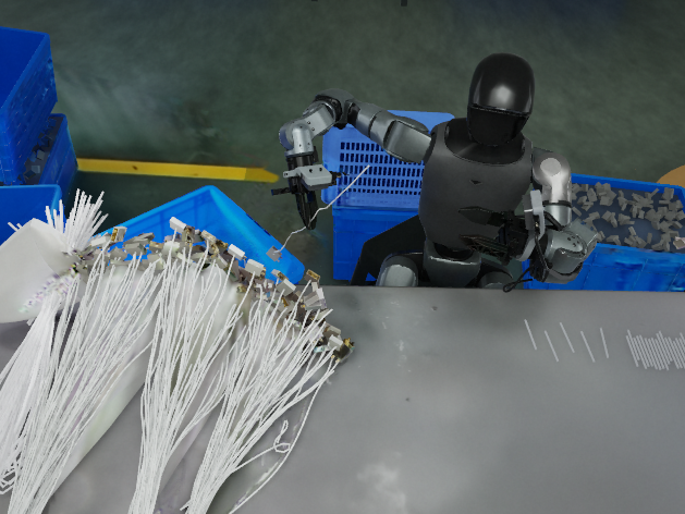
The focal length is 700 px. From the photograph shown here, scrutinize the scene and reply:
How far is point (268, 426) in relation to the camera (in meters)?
1.25

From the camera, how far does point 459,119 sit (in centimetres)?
136.2

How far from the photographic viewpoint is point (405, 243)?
2114 millimetres

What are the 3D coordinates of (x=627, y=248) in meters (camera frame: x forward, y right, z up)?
(2.289, 0.931, 0.027)

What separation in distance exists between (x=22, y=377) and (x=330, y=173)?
0.63 meters

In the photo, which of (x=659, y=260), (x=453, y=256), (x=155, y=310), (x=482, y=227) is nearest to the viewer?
(x=155, y=310)

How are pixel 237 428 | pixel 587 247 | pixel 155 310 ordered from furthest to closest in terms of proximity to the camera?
pixel 155 310 > pixel 237 428 > pixel 587 247

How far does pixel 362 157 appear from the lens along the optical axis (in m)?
2.25

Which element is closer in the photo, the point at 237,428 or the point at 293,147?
the point at 237,428

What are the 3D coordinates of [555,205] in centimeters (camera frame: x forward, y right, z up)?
(130.7, 39.8, 9.6)

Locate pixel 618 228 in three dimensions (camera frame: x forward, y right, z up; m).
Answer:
(2.410, 0.947, 0.099)

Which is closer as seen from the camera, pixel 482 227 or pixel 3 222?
pixel 482 227

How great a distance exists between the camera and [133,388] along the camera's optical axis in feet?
4.26

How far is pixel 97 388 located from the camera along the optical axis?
3.879 feet

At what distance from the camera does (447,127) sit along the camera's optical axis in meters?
1.33

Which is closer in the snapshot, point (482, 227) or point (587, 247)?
point (587, 247)

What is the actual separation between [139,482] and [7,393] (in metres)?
0.27

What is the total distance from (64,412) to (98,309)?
188 mm

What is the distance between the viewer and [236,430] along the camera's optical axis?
1.20 meters

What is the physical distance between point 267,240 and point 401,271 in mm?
456

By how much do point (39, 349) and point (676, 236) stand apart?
203.1 centimetres

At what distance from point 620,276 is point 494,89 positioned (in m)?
1.45

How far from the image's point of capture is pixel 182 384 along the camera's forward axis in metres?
1.20
